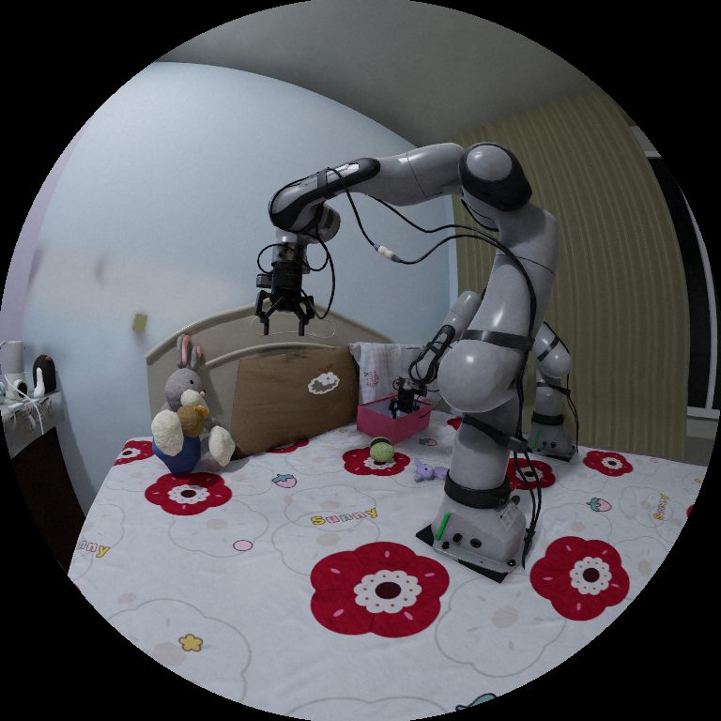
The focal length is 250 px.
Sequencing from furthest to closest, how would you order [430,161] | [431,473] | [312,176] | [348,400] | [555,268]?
1. [348,400]
2. [431,473]
3. [312,176]
4. [430,161]
5. [555,268]

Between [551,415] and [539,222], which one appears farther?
[551,415]

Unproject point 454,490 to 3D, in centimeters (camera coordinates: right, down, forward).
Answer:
(16.6, 22.9, 37.9)

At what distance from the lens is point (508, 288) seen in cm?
31.2

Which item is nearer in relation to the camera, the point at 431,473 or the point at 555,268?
the point at 555,268

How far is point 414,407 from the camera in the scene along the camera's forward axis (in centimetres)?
105.9

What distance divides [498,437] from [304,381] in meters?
0.749

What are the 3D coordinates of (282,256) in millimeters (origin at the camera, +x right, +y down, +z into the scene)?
(-184, -243, 533)

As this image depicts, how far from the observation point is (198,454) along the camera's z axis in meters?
0.588

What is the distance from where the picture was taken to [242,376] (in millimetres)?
826

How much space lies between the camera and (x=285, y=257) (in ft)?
1.755

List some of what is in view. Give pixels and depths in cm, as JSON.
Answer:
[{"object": "grey plush rabbit", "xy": [188, 398], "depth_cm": 60.0}, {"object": "brown cushion", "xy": [293, 414], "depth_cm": 88.4}]

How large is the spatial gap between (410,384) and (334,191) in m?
0.823

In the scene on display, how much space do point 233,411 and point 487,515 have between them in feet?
2.532

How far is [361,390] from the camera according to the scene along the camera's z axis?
1168 millimetres

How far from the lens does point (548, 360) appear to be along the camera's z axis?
67.7 centimetres

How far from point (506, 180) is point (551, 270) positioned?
0.485ft

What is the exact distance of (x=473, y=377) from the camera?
0.296m
